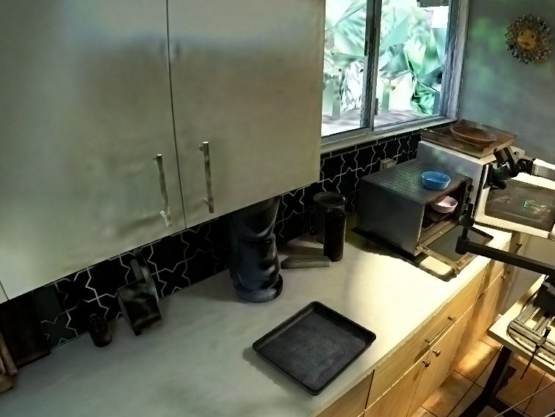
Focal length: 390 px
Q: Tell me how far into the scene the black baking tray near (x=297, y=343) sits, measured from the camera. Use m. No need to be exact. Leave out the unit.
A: 1.05
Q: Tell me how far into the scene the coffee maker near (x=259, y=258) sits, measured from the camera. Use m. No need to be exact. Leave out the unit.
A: 1.16
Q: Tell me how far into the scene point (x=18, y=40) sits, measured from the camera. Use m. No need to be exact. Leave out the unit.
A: 0.46
